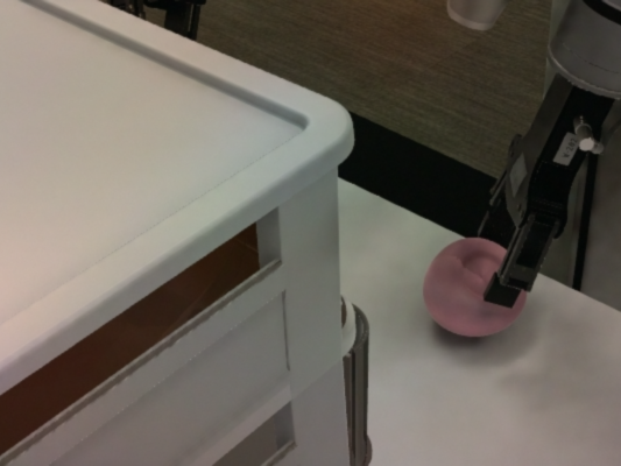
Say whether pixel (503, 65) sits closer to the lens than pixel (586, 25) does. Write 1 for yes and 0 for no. 0
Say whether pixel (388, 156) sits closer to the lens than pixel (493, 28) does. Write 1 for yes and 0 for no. 1
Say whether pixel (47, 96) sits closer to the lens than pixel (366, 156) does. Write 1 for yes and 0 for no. 1
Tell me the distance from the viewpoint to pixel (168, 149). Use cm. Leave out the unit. 41
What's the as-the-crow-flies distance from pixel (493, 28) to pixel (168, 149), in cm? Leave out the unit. 232
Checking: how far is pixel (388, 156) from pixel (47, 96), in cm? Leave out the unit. 182
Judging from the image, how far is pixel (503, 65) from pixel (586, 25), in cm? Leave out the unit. 193
